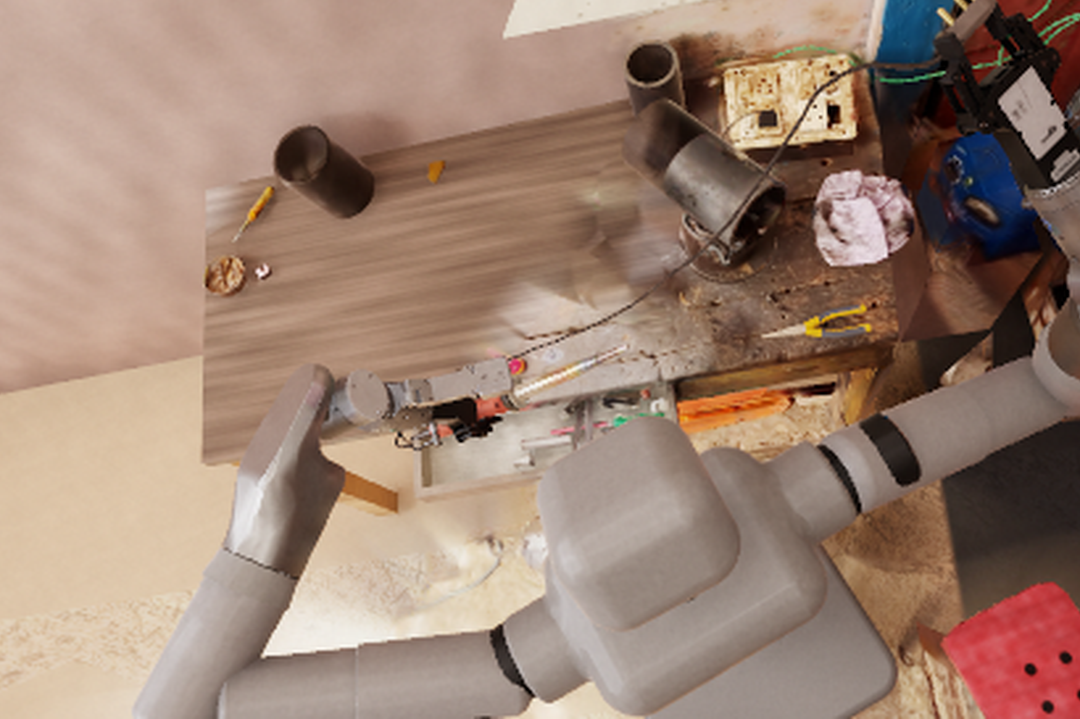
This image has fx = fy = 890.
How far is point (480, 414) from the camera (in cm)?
120.4
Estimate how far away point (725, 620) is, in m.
0.860
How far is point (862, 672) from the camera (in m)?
1.693
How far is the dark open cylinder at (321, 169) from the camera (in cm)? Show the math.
Physical size ≈ 18.0 cm
Opposite edges: (279, 141), (369, 202)
Size in the image = sqrt((369 - 279)^2 + (202 - 141)^2) = 109 px
Depth = focal length * physical size / size in the image = 890 * 18.0 / 109 = 147.0 cm
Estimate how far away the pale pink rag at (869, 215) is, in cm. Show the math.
Physical size ≈ 15.4 cm
Opposite edges: (814, 220), (913, 212)
Size in the image = sqrt((913 - 814)^2 + (220 - 212)^2) = 99 px
Depth = focal length * physical size / size in the image = 890 * 15.4 / 99 = 138.4 cm
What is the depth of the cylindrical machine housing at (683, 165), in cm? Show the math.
Physical size ≈ 10.9 cm
Opposite edges: (663, 193), (710, 131)
Size in the image = sqrt((710 - 663)^2 + (193 - 131)^2) = 78 px
Depth = focal length * physical size / size in the image = 890 * 10.9 / 78 = 124.4 cm
